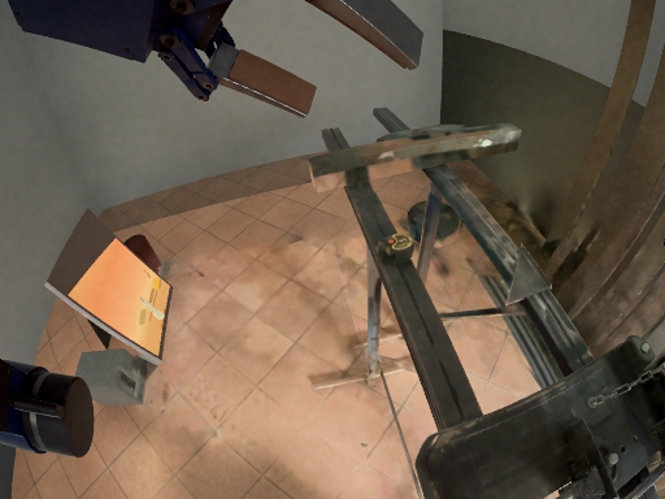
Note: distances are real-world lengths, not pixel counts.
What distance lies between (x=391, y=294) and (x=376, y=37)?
513 millimetres

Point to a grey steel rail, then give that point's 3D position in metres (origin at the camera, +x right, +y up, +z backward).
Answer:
(455,187), at (0.328, 0.165, -0.788)

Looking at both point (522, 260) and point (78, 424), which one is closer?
point (78, 424)

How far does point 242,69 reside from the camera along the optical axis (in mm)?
149

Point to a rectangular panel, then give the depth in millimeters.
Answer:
(103,269), 1392 millimeters

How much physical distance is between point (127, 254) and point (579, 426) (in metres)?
2.077

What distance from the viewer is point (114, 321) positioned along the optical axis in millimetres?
1337

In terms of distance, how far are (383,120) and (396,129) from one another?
117 mm

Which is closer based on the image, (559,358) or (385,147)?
(559,358)

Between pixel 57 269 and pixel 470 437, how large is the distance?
1665 mm

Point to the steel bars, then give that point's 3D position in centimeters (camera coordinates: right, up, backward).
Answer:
(544, 358), at (107.6, -54.9, -127.8)

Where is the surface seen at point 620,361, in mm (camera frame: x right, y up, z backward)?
(462, -181, -332)

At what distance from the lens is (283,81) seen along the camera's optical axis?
164 millimetres

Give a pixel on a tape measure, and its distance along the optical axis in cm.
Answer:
[387,247], 61.3 cm

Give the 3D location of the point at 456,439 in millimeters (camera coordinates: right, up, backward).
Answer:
(155, -237, -322)

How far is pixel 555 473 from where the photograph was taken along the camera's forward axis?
0.256m

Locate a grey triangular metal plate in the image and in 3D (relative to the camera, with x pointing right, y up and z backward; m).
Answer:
(530, 277), at (0.401, -0.057, -0.549)

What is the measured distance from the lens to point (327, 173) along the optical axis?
78.7 cm

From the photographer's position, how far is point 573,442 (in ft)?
0.884

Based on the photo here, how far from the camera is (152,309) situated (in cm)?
166.2

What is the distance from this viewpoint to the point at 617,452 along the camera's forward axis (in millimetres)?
240

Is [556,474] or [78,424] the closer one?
[78,424]

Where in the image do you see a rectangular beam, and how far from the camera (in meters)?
[413, 147], 0.799 meters
